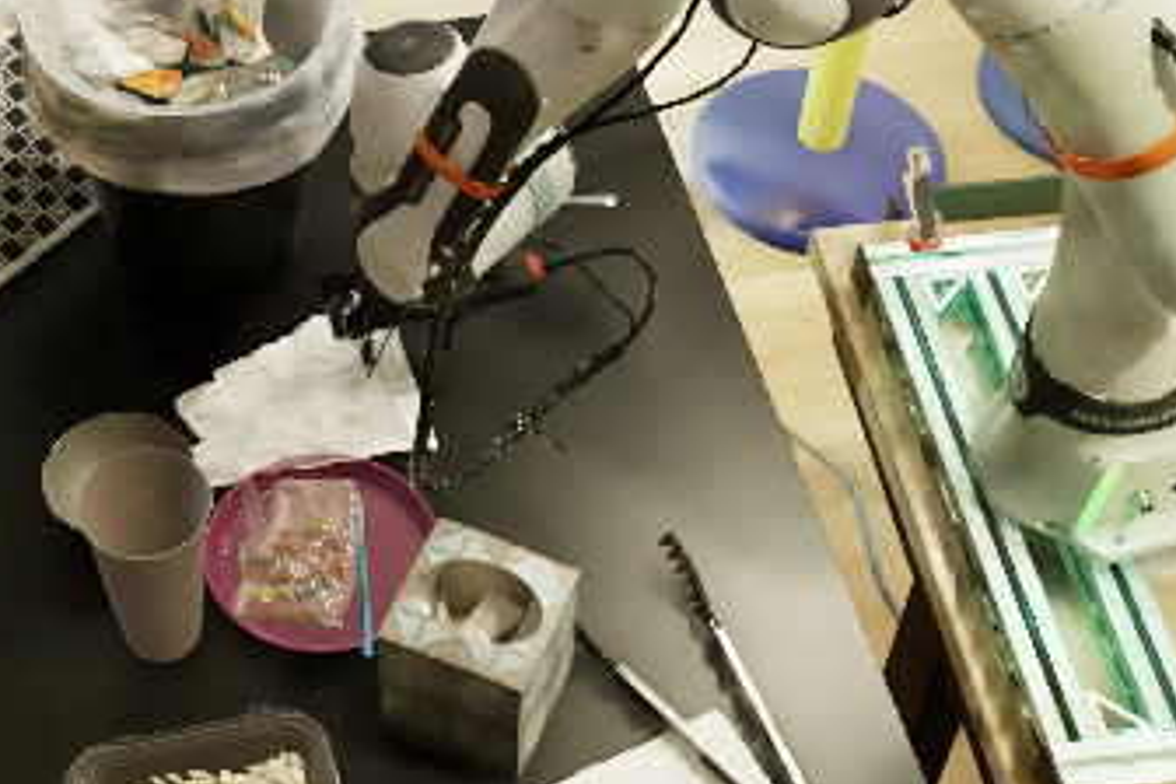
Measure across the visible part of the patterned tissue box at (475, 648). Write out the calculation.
True size: about 16.8 cm
Edges: (434, 749), (517, 546)
Apparent size = sqrt((517 - 434)^2 + (749 - 546)^2) = 219 px
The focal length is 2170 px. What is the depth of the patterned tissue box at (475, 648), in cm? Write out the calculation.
Depth = focal length * true size / apparent size = 2170 * 16.8 / 219 = 166.5 cm
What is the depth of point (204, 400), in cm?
183.2
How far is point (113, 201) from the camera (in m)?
1.827
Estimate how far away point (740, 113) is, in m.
3.026
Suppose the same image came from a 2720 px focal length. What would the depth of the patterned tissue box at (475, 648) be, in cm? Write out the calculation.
Depth = focal length * true size / apparent size = 2720 * 16.8 / 219 = 208.7 cm
